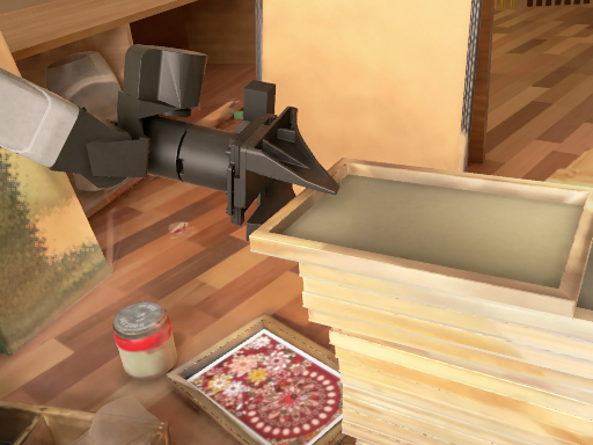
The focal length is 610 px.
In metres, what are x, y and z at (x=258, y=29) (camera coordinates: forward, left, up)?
(1.054, 0.065, 0.334)

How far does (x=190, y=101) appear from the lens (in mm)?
557

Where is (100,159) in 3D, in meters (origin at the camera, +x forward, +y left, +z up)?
(0.513, 0.166, 0.053)

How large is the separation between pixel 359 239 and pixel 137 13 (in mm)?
981

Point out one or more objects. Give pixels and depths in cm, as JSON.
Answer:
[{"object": "small jar", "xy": [140, 369], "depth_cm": 75.3}]

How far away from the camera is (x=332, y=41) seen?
3.289 feet

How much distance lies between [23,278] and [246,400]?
381 millimetres

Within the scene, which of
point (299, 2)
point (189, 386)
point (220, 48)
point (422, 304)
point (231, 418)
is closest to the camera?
point (422, 304)

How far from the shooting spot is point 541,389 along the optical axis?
41.6cm

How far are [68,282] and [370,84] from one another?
568 mm

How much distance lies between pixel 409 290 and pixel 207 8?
75.34 inches

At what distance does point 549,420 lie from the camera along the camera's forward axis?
0.422 metres

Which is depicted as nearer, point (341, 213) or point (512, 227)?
point (512, 227)

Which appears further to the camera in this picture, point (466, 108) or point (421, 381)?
point (466, 108)

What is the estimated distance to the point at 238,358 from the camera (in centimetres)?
78.0

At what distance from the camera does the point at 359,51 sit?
98.7cm

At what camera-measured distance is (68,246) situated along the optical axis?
3.055 feet

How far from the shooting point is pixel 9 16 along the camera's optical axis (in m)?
1.372
